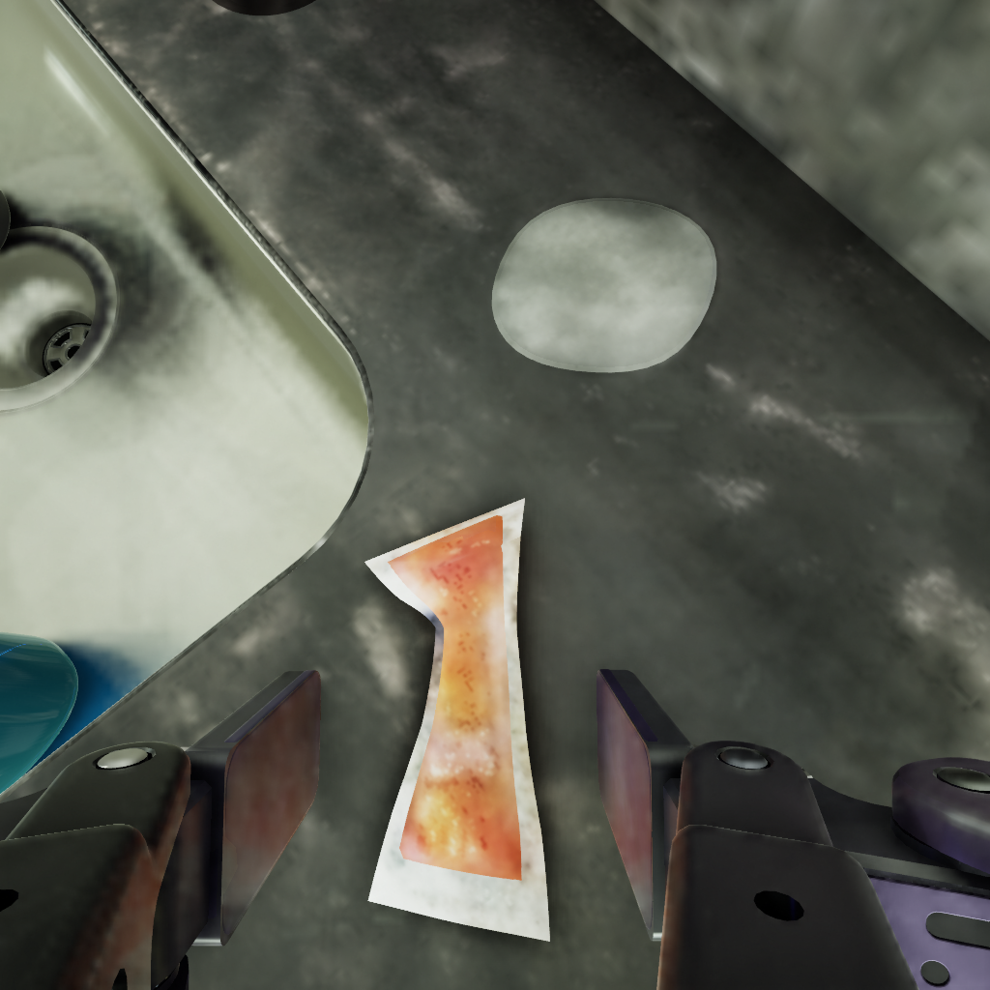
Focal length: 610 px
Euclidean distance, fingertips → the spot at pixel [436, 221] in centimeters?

The distance separating the spot at pixel [436, 221] from the fingertips is 13.0 cm.

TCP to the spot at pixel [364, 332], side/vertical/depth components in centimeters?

Your fingertips get to the spot at pixel [364, 332] if you move the hand 2.8 cm to the left, 8.4 cm up and 5.0 cm forward.

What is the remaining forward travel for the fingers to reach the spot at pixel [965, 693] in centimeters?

For the fingertips to be even with the spot at pixel [965, 693], the arm must advance 2.5 cm.

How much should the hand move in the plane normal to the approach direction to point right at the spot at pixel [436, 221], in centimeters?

The alignment correction needed for the spot at pixel [436, 221] in the end effector's frame is 1.0 cm to the left and 11.6 cm up.

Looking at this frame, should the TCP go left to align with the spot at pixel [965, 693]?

No

